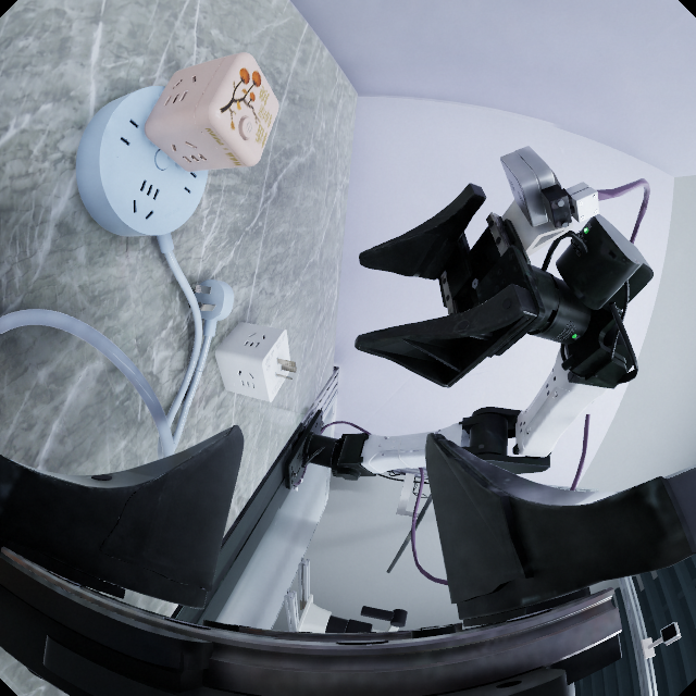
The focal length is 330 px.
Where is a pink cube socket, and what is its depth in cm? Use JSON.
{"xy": [214, 128], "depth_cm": 13.4}
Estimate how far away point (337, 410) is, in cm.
98.3
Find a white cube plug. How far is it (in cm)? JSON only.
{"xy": [258, 370], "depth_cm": 31.5}
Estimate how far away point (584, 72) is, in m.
0.29
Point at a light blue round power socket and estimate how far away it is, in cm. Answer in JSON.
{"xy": [109, 146], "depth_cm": 12.0}
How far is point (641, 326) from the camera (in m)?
0.66
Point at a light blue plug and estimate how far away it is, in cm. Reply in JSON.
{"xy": [216, 307], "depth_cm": 26.7}
